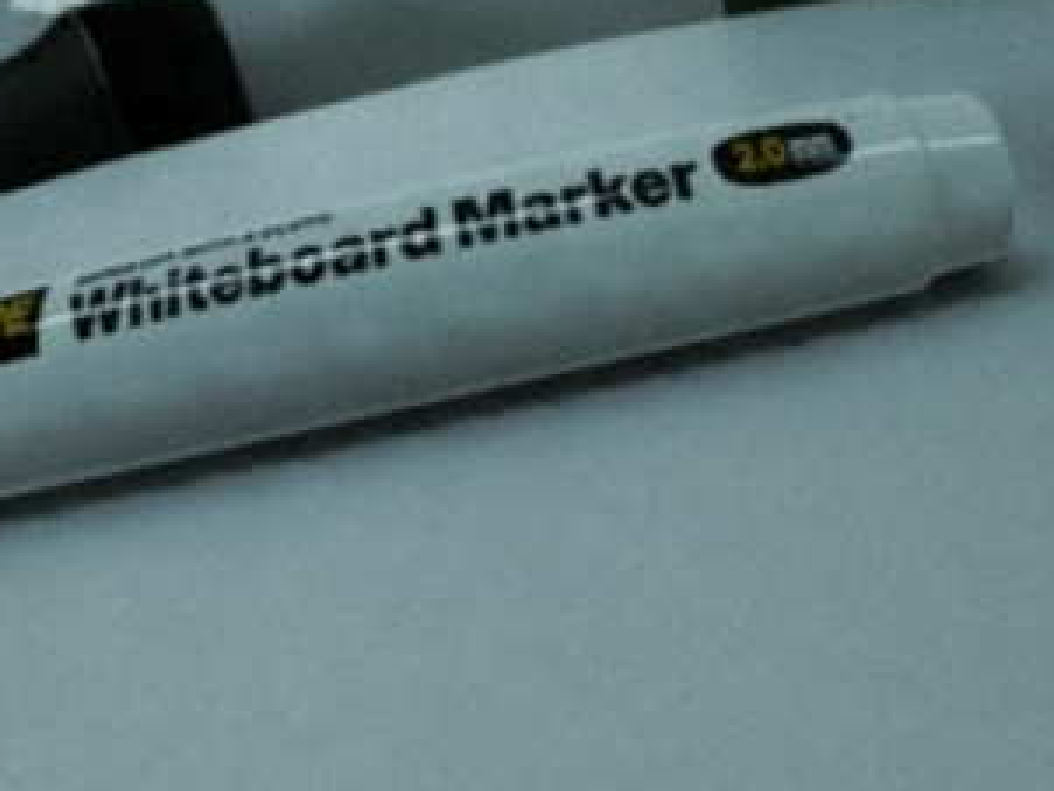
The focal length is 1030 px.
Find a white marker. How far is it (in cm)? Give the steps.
Pixel: (225, 362)
Endpoints: (373, 196), (420, 402)
Size in pixels = √((420 - 373)² + (402 - 196)²) = 211 px
Actual size ≈ 1.4 cm
Distance = focal length · actual size / size in pixels = 1030 · 1.4 / 211 = 6.8 cm
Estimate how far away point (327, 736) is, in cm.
3.9
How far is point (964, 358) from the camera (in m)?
0.060
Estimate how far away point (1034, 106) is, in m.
0.130
